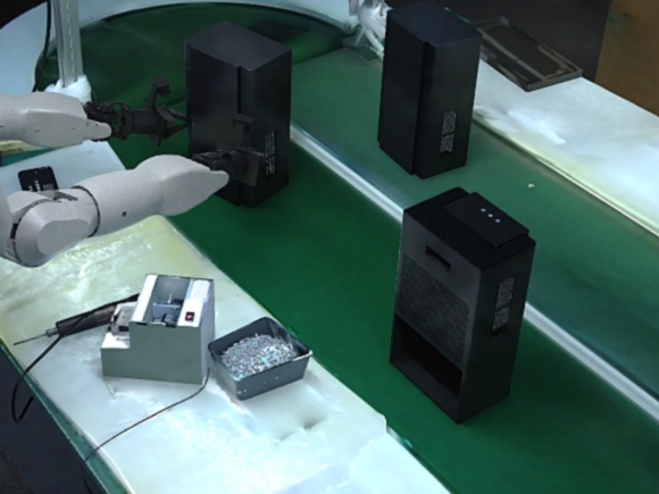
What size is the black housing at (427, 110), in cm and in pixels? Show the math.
Actual size ≈ 40.9 cm
Edges: (422, 179), (436, 2)
Size in the image = √((436 - 422)² + (179 - 2)²) = 178 px
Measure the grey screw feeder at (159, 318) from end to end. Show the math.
Actual size ≈ 18.4 cm
Edges: (154, 380), (163, 274)
Size in the image = √((163 - 154)² + (380 - 274)²) = 106 px
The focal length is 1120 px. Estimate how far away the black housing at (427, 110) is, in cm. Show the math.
Depth = focal length · actual size / size in the image = 1120 · 40.9 / 178 = 257.3 cm
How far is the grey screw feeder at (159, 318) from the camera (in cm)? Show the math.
Depth = focal length · actual size / size in the image = 1120 · 18.4 / 106 = 194.4 cm
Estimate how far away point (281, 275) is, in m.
2.281
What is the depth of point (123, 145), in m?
2.646
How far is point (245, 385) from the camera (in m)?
1.921
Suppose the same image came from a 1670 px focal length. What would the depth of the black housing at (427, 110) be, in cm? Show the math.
Depth = focal length · actual size / size in the image = 1670 · 40.9 / 178 = 383.7 cm
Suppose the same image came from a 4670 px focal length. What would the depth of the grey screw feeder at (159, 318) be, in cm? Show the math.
Depth = focal length · actual size / size in the image = 4670 · 18.4 / 106 = 810.6 cm
